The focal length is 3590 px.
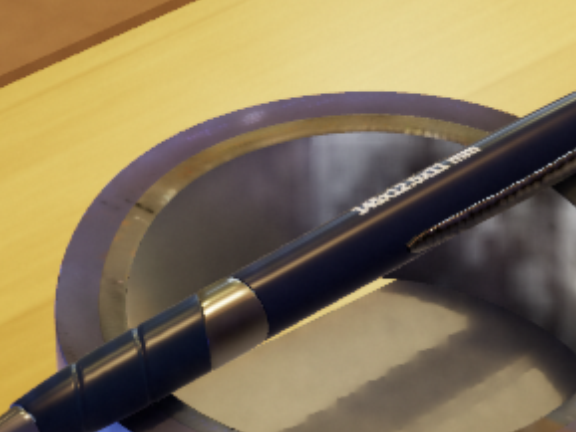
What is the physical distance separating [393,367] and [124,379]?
0.066 metres

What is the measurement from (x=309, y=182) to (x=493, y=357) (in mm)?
40

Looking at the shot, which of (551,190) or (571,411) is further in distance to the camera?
(551,190)

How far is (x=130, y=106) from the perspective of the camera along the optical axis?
1.835 meters

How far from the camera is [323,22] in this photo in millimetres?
1891

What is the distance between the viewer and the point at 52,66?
1861 millimetres

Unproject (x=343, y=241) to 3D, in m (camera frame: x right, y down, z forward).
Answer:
(0.008, 0.004, 0.530)

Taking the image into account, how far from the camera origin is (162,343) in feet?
1.681

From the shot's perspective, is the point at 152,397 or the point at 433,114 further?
the point at 433,114

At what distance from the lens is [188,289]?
0.562 metres

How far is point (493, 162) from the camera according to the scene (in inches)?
21.44

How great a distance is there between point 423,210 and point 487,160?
0.048ft

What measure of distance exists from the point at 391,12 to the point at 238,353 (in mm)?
1384

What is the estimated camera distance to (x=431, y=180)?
0.540 metres

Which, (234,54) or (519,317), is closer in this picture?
(519,317)

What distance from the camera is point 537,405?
555mm

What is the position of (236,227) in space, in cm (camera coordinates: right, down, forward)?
(-0.8, 0.2, 56.7)
